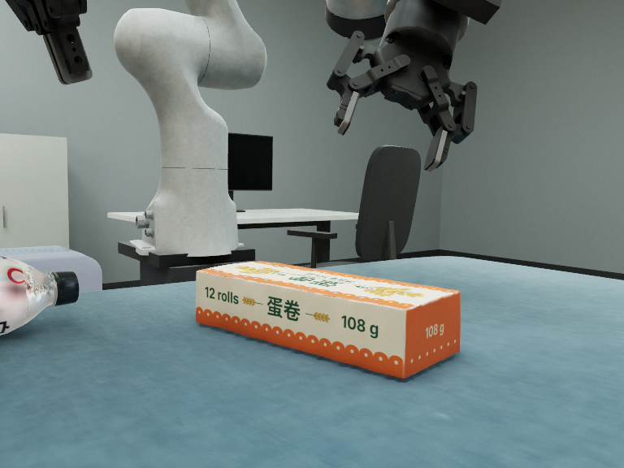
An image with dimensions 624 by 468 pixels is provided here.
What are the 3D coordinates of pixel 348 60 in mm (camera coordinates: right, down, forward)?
(35, -165, 527)

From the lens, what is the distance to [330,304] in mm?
414

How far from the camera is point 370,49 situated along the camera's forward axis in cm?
54.8

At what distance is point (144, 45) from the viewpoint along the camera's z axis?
0.82 meters

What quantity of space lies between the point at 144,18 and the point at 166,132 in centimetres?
17.1

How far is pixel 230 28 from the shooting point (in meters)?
0.90

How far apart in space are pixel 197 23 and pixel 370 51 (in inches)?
16.89

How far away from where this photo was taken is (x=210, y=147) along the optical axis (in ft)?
2.92

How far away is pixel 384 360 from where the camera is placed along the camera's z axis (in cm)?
38.7

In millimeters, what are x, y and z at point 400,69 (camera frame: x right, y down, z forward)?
(85, -158, 535)

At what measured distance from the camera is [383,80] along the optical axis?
21.15 inches

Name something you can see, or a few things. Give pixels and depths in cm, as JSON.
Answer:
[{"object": "orange snack box", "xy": [333, 315], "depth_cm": 41.2}]

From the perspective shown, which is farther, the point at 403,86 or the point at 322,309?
the point at 403,86

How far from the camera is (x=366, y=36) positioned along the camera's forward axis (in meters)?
0.70

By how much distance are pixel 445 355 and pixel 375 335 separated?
0.07 meters

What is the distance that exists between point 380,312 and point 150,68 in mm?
622

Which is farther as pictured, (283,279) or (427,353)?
(283,279)

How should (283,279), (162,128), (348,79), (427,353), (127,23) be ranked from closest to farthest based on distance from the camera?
(427,353), (283,279), (348,79), (127,23), (162,128)
